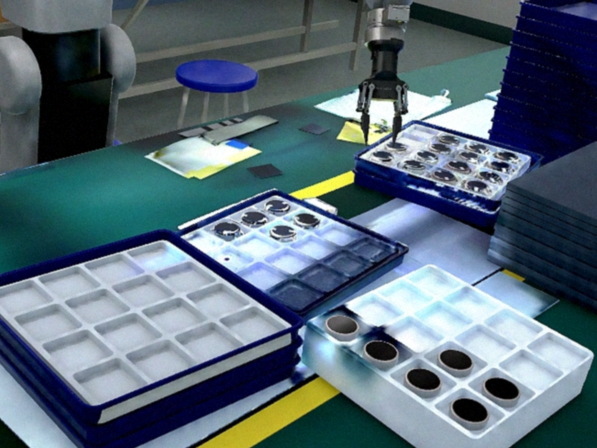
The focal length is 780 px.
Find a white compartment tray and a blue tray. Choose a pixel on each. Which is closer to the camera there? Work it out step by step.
White compartment tray: at (430, 370), depth ≈ 94.4 cm
Blue tray: at (496, 205), depth ≈ 138.1 cm
Depths: 94.4 < 138.1
Answer: white compartment tray
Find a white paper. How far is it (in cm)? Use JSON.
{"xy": [196, 148], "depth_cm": 162.4}
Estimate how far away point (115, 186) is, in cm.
144.6
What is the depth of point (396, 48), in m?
1.477
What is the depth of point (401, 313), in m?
1.043
